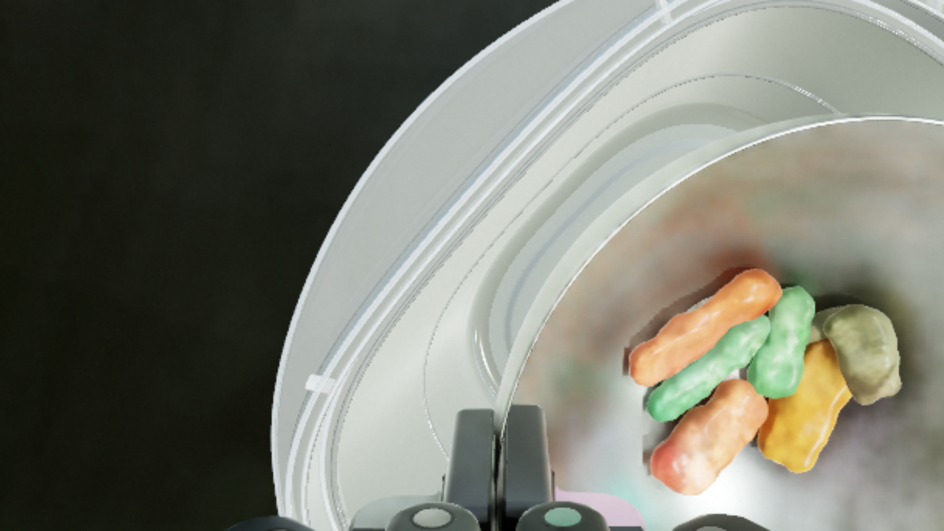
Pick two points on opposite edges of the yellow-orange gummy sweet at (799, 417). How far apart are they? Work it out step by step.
Physical span ≈ 2.8 cm
Endpoints: (774, 462), (835, 354)
Apparent span = √((835 - 774)² + (462 - 354)²) = 124 px
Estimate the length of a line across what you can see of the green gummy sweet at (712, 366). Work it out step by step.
Physical span ≈ 3.3 cm
Endpoints: (651, 415), (769, 322)
Apparent span = √((769 - 651)² + (415 - 322)²) = 150 px
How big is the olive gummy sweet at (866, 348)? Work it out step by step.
Physical span ≈ 2.1 cm
Endpoints: (849, 306), (885, 395)
Apparent span = √((885 - 849)² + (395 - 306)²) = 96 px
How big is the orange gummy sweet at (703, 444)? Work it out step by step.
Physical span ≈ 2.9 cm
Endpoints: (666, 486), (753, 388)
Apparent span = √((753 - 666)² + (486 - 388)²) = 131 px
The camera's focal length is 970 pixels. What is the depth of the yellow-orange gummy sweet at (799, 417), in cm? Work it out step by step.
Depth = focal length × physical span / apparent span = 970 × 2.8 / 124 = 21.9 cm
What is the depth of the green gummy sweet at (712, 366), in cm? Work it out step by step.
Depth = focal length × physical span / apparent span = 970 × 3.3 / 150 = 21.3 cm
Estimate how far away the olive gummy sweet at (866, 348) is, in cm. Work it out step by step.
Depth = focal length × physical span / apparent span = 970 × 2.1 / 96 = 21.2 cm
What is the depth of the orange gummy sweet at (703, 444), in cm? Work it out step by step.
Depth = focal length × physical span / apparent span = 970 × 2.9 / 131 = 21.5 cm
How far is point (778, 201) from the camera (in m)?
0.20
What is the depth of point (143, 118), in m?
0.24
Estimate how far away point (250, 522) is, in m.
0.12
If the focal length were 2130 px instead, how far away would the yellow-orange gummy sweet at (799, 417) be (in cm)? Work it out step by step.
Depth = focal length × physical span / apparent span = 2130 × 2.8 / 124 = 48.1 cm
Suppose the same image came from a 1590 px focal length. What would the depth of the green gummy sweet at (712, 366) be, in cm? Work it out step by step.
Depth = focal length × physical span / apparent span = 1590 × 3.3 / 150 = 35.0 cm
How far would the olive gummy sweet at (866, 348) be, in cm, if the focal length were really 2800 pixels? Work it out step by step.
Depth = focal length × physical span / apparent span = 2800 × 2.1 / 96 = 61.2 cm
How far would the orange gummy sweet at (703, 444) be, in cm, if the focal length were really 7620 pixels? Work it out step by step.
Depth = focal length × physical span / apparent span = 7620 × 2.9 / 131 = 168.7 cm
